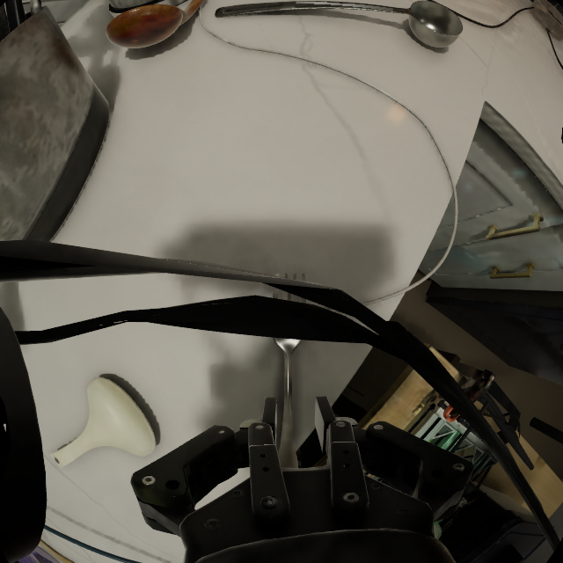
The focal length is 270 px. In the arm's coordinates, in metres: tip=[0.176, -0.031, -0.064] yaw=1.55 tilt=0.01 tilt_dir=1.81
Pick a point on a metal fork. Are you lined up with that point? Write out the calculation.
Metal fork: at (288, 453)
Spot straight below the gripper: (292, 389)
Gap right in the image ~ -0.004 m
Gap up in the image ~ -0.060 m
Image right, in the arm's axes = (cos(yaw), sin(yaw)) = (cos(1.55), sin(1.55)) = (0.021, 1.000)
Image up, in the arm's axes = (-sin(yaw), cos(yaw)) = (-1.000, 0.021)
Move = gap right * image right + gap up * image up = -0.004 * (0.021, 1.000) + (-0.060) * (-1.000, 0.021) = (0.060, -0.005) m
Goal = tip + move = (0.176, -0.031) + (0.060, -0.005) = (0.236, -0.036) m
Length of the move = sqrt(0.060**2 + (-0.005)**2) = 0.060 m
Lined up (within 0.02 m)? 0.060 >= 0.02, so no
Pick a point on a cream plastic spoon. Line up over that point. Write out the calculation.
Cream plastic spoon: at (117, 430)
Spot straight below the gripper: (292, 389)
Gap right in the image ~ -0.164 m
Gap up in the image ~ -0.054 m
Image right, in the arm's axes = (cos(yaw), sin(yaw)) = (cos(1.55), sin(1.55)) = (0.021, 1.000)
Image up, in the arm's axes = (-sin(yaw), cos(yaw)) = (-1.000, 0.021)
Move = gap right * image right + gap up * image up = -0.164 * (0.021, 1.000) + (-0.054) * (-1.000, 0.021) = (0.051, -0.165) m
Goal = tip + move = (0.176, -0.031) + (0.051, -0.165) = (0.227, -0.196) m
Length of the move = sqrt(0.051**2 + (-0.165)**2) = 0.173 m
Lined up before moving (within 0.02 m)? 0.173 >= 0.02, so no
